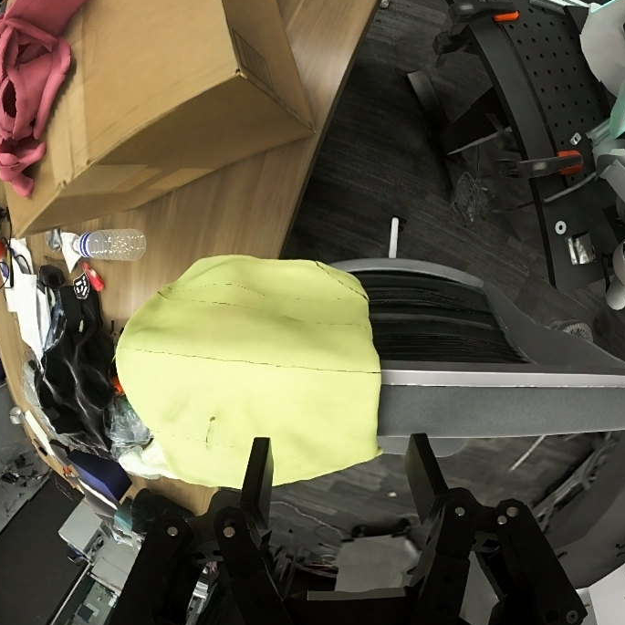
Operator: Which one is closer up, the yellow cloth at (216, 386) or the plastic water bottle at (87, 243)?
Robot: yellow cloth
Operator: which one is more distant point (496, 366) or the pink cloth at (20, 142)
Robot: pink cloth at (20, 142)
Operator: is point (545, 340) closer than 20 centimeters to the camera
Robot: No
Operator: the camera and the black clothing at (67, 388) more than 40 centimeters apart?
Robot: Yes
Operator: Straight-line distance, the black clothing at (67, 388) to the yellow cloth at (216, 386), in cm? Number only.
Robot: 75.2
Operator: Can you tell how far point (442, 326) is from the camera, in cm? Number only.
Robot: 51.2
